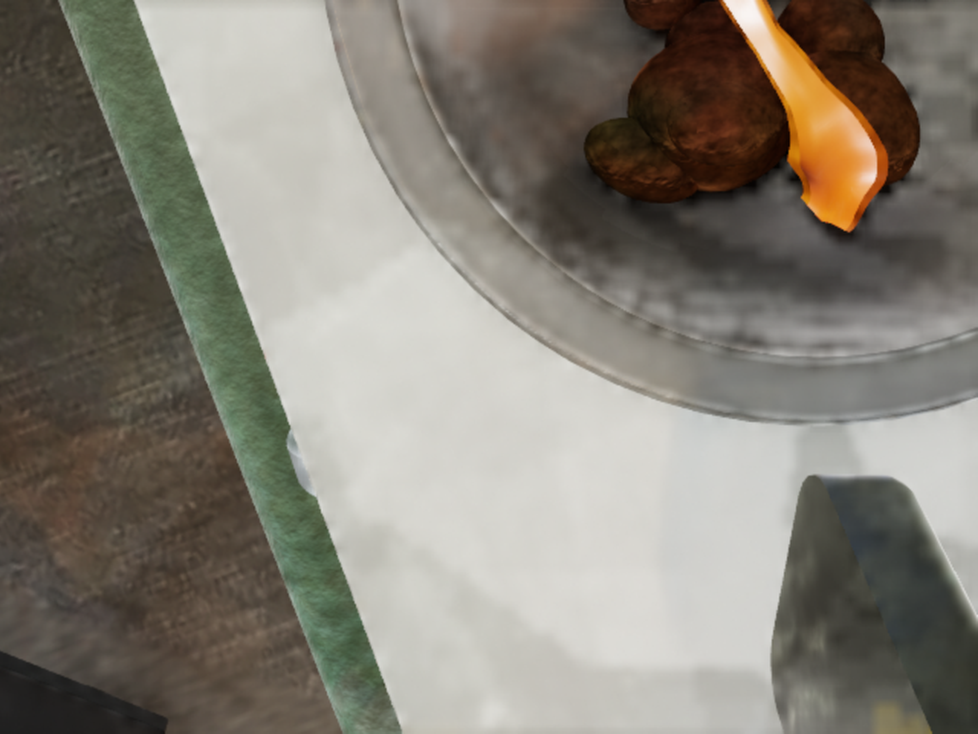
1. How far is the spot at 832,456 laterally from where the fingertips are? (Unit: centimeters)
Right by 8.5 cm
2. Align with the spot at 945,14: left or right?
Right
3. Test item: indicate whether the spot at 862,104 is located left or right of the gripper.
Right
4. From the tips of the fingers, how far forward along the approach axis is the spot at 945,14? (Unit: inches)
7.0 in
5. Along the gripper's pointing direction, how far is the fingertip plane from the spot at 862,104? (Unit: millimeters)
147 mm
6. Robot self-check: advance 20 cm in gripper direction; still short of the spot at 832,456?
No
